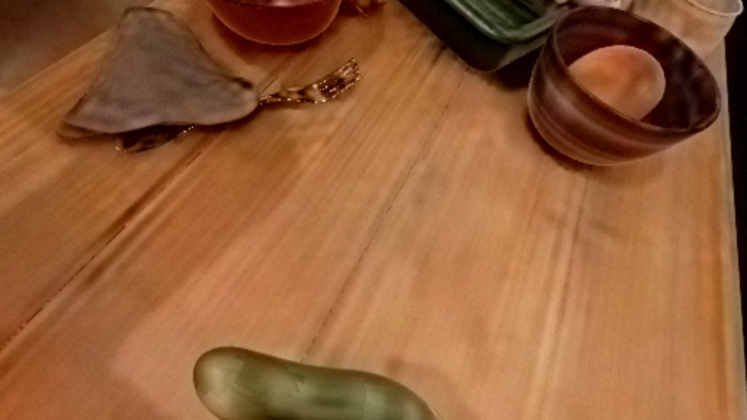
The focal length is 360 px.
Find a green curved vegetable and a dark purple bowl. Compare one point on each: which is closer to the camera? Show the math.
Green curved vegetable: pixel (233, 393), depth ≈ 6.2 cm
Dark purple bowl: pixel (589, 130), depth ≈ 26.9 cm
Compare the depths: 6.2 < 26.9
Closer: green curved vegetable
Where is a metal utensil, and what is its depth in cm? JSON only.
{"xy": [307, 96], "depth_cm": 31.1}
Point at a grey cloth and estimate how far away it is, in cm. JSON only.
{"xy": [160, 58], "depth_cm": 29.0}
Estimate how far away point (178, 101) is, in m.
0.267
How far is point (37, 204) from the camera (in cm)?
23.4
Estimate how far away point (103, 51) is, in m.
0.301
